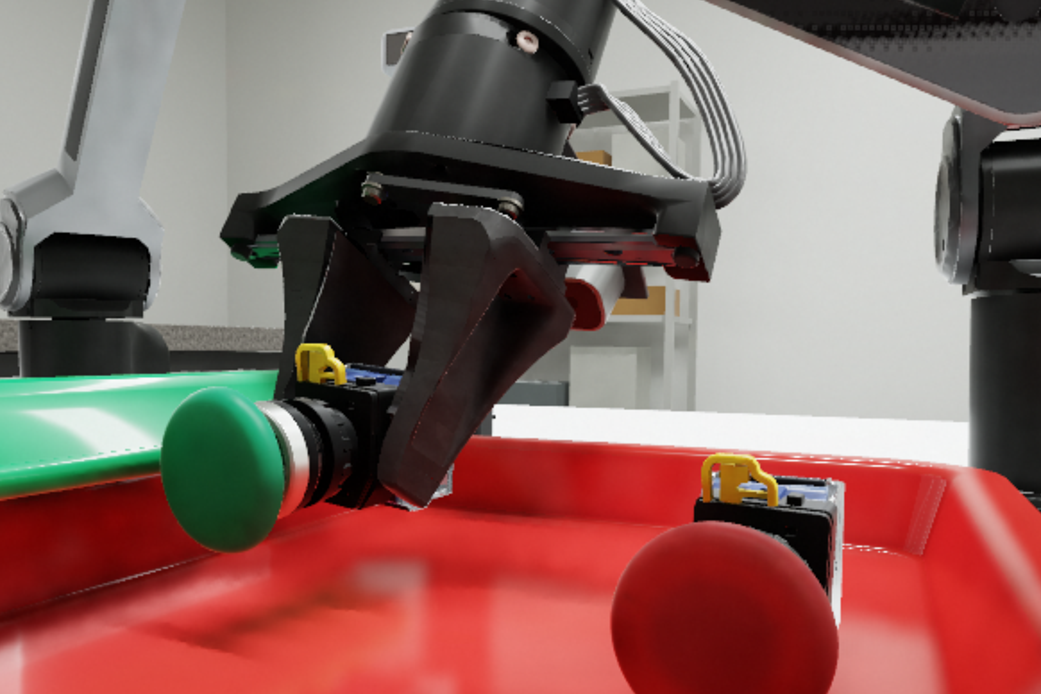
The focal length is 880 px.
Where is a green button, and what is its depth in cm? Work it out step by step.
Pixel: (301, 451)
Edges: (161, 475), (389, 419)
Span in pixels = sqrt((389 - 161)^2 + (475 - 419)^2) = 235 px
Physical span: about 5.5 cm
Depth = focal length * physical span / span in pixels = 880 * 5.5 / 235 = 20.6 cm
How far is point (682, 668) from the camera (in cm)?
14.5
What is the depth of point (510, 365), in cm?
24.2
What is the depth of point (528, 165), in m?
0.225
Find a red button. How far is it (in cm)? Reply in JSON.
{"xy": [737, 571], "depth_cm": 14.0}
